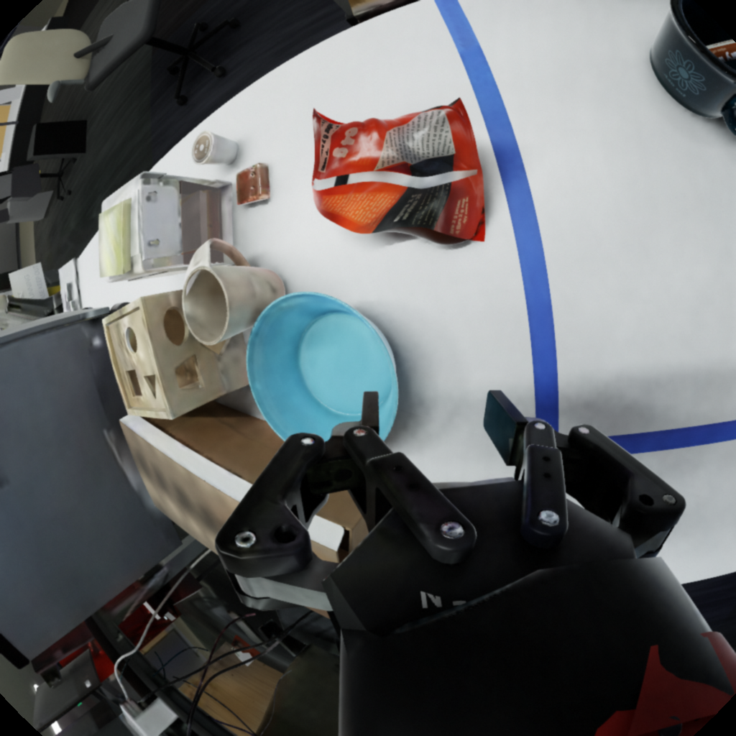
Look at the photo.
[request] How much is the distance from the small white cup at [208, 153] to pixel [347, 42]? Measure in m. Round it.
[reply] 0.21
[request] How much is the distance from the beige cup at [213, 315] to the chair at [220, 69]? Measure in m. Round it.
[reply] 1.65
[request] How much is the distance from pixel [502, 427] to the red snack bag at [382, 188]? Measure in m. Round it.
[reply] 0.20
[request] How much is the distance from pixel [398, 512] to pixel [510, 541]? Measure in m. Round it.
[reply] 0.03
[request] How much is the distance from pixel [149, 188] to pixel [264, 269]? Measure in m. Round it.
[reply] 0.17
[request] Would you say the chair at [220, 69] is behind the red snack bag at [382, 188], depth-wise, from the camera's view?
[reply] yes
